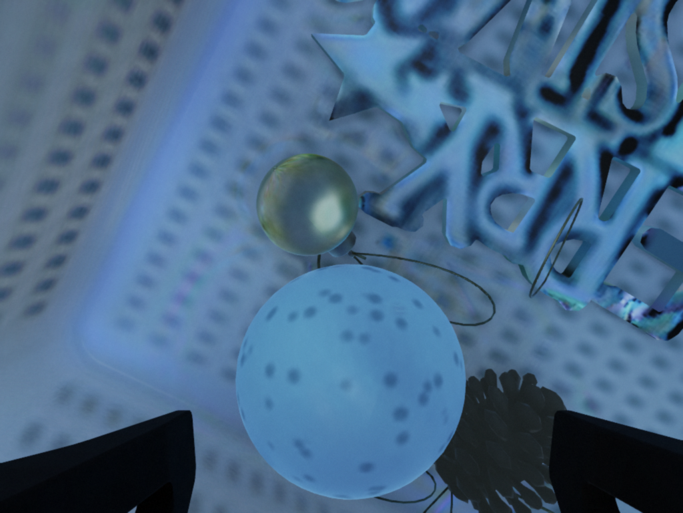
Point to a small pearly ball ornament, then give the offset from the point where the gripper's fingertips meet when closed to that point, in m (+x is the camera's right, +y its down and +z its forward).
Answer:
(304, 203), offset (-0.015, -0.049, 0.032)

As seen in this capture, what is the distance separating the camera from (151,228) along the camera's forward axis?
0.173 meters

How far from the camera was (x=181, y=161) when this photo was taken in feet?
0.556

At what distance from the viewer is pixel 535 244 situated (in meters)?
0.172

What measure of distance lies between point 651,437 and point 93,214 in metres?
0.137

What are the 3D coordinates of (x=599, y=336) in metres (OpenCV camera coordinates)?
(0.081, 0.025, 0.185)

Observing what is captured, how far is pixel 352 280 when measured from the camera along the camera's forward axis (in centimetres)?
13.9

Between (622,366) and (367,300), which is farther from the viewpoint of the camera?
(622,366)

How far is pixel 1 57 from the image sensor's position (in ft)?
0.346

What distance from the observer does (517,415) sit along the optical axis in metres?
0.157

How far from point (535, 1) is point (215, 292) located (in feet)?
0.400

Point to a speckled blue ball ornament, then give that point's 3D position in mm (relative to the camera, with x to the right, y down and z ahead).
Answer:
[316,379], at (-5, 26, 125)

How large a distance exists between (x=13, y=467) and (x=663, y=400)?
0.619 feet

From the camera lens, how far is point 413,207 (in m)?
0.169

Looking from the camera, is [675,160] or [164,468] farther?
[675,160]

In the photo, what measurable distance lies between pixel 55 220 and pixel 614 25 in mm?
155

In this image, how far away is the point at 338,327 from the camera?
0.422 feet

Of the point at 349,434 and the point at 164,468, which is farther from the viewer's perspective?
the point at 349,434

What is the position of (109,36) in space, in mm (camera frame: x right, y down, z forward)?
(-50, -48, 127)
